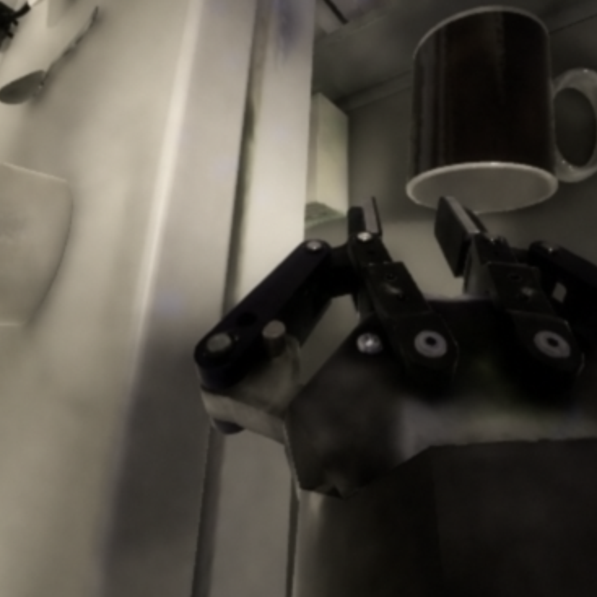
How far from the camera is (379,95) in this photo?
289 mm

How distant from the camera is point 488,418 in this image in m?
0.069

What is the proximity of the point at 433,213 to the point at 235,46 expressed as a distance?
0.184 metres

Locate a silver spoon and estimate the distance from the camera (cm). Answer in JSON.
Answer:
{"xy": [30, 82], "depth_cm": 30.4}

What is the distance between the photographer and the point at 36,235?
177 mm

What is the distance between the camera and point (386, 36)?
0.234 metres

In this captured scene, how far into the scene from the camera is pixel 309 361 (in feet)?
1.087

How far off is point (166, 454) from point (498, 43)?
9.56 inches

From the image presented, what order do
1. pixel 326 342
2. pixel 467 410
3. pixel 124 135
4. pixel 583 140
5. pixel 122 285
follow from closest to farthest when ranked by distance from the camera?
pixel 467 410 < pixel 122 285 < pixel 124 135 < pixel 583 140 < pixel 326 342

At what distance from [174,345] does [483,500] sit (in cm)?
11.7

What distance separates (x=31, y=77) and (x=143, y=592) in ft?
1.252

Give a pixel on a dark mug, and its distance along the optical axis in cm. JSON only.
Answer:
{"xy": [505, 114], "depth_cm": 14.6}

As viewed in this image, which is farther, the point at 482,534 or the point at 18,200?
the point at 18,200

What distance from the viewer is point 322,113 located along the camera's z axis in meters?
0.280

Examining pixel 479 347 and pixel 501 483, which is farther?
pixel 479 347

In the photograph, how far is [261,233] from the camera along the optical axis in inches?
7.80

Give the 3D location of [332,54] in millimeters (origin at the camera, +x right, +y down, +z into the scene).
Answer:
(32, -222, 261)

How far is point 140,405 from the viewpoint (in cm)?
13.2

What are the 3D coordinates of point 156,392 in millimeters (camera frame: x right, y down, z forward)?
(-45, 27, 135)
